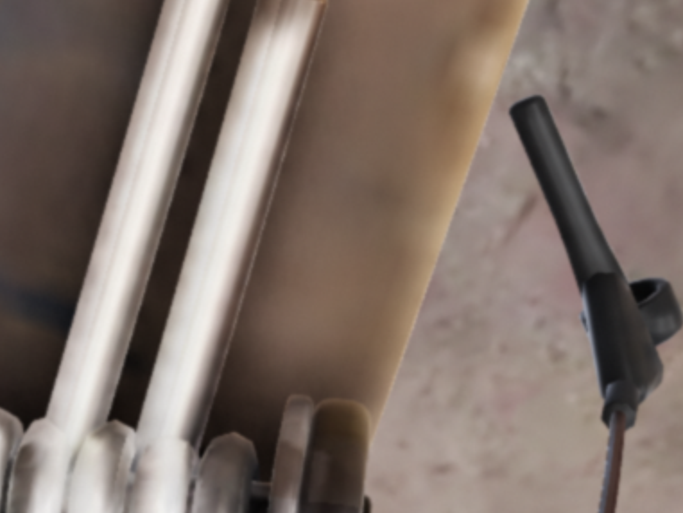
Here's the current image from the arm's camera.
Input: Is pixel (x=465, y=427) nearer to the camera than pixel (x=212, y=79), or the other way round?
A: pixel (x=212, y=79)
B: pixel (x=465, y=427)
Output: A
Input: Based on this photo, what's the distance between pixel (x=137, y=325) and pixel (x=592, y=15)?
A: 1.935 m
B: 0.968 m
C: 3.866 m
Output: B
Input: How far does the camera sit from pixel (x=137, y=325)?
A: 0.219 m
B: 0.127 m
C: 0.073 m
Output: B
Input: Depth estimate for pixel (x=649, y=43), please.
A: 0.521 m
B: 1.069 m
Output: B
Input: What's the range from the camera to pixel (x=409, y=58)?
A: 0.028 m
B: 0.116 m
C: 0.057 m
Output: B
Input: How far into the scene is pixel (x=592, y=15), counting from the camera?
A: 0.494 m
B: 0.229 m
C: 2.298 m
D: 1.066 m
Output: D
